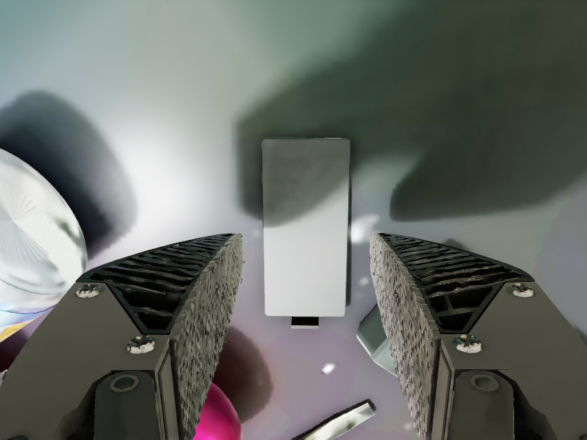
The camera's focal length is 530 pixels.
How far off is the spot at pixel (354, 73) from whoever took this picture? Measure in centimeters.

16.1 cm

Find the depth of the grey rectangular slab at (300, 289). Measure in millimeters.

181 mm

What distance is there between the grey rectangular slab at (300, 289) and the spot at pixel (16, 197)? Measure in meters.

0.093 m

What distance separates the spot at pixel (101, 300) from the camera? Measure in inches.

4.0 in

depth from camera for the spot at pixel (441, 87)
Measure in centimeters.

16.1 cm

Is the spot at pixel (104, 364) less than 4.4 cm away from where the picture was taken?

no

